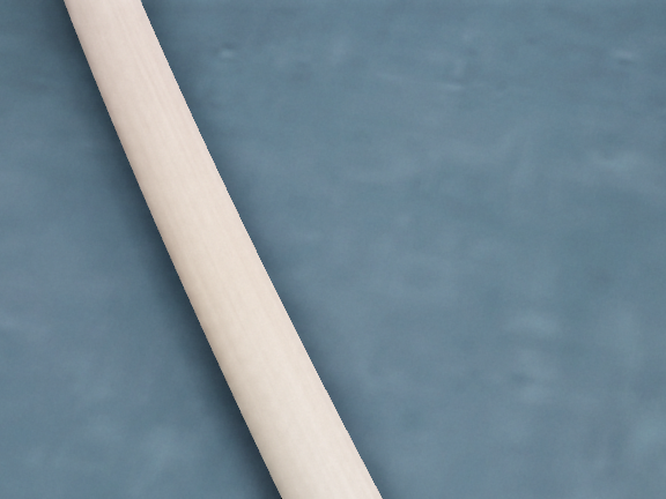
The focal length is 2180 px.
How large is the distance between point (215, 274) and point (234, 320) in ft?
0.039

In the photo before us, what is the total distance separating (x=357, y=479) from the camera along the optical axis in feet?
1.165

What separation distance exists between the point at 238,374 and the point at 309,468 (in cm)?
2.6

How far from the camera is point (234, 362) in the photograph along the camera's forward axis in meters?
0.377

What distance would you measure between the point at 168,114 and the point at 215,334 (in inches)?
2.19

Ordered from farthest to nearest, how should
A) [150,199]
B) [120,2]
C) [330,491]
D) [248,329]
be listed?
[120,2], [150,199], [248,329], [330,491]

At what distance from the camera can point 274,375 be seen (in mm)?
371

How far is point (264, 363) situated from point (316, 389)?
1.0 cm

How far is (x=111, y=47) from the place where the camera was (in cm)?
43.5

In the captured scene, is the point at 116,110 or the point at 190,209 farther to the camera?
the point at 116,110

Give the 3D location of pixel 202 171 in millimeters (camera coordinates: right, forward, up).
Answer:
(-24, 409, 15)

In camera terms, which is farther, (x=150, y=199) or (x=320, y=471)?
(x=150, y=199)

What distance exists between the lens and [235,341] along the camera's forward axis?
37.9 cm

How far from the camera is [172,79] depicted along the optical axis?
0.432m

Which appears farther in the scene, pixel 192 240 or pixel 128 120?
pixel 128 120

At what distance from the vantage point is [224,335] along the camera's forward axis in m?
0.381

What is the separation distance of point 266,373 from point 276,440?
0.54 inches

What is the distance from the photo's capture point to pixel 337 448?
35.9 centimetres

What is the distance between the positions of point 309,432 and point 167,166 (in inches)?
2.82

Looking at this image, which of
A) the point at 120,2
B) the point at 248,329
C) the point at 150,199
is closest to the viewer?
the point at 248,329

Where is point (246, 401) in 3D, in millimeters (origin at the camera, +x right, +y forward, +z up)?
(-15, 372, -26)

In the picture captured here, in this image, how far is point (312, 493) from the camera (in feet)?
1.160

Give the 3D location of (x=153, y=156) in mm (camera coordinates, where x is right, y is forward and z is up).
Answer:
(-34, 413, 18)
